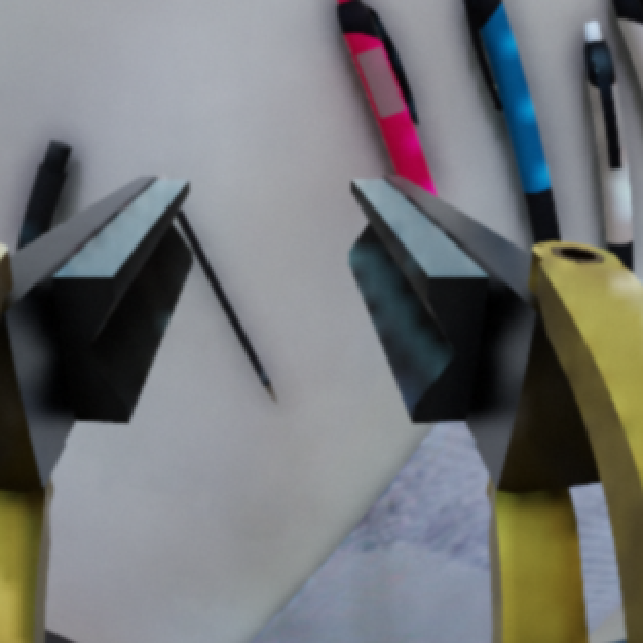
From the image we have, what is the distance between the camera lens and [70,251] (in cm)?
6.9

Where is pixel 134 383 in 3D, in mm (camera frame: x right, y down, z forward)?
(-25, 9, 74)

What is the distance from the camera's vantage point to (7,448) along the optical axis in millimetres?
54

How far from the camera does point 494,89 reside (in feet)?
0.589

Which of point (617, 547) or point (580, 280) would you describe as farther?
point (580, 280)

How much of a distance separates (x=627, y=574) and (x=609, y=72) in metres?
0.200

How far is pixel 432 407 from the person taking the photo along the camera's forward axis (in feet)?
0.240

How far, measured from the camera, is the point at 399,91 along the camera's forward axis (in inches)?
6.88

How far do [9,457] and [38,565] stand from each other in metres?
0.013

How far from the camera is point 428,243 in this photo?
0.259 ft

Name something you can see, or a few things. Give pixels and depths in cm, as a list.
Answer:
- blue pen (494,19): 16.6 cm
- white pen (604,122): 18.1 cm

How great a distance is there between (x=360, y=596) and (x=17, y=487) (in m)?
0.255

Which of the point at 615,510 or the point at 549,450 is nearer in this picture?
the point at 615,510

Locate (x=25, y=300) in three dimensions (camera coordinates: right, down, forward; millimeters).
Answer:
(-31, -2, 54)

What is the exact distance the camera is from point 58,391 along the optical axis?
0.064 m

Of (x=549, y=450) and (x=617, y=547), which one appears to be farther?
(x=549, y=450)

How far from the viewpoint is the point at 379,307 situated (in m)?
0.100

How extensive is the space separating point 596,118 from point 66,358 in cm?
19.6
